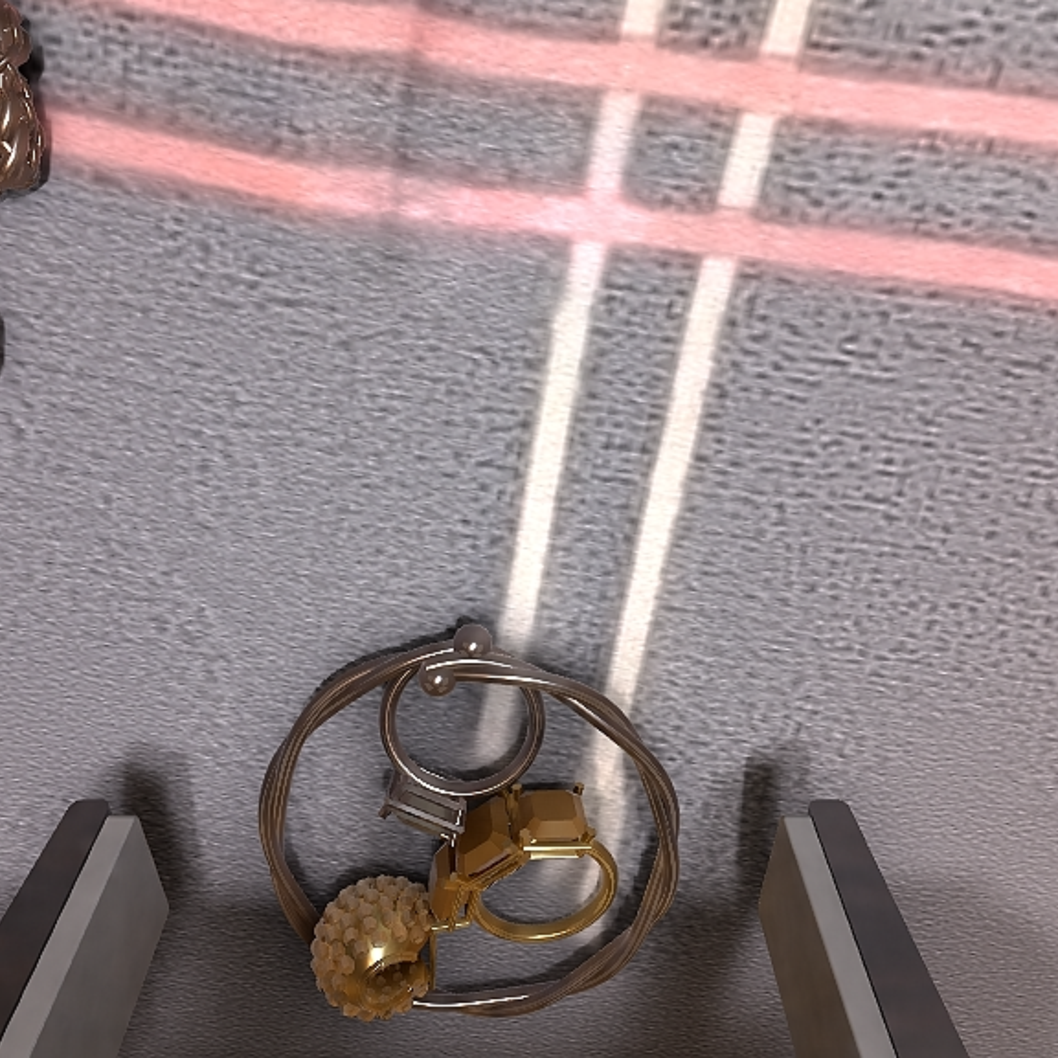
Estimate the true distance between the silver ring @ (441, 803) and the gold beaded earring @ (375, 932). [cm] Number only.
1.8
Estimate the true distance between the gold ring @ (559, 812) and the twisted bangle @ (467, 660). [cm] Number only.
2.4
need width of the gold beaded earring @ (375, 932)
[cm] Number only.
1.6
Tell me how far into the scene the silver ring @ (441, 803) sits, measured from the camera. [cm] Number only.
10.2
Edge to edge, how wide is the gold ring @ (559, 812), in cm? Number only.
2.3
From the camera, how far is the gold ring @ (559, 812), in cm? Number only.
10.5
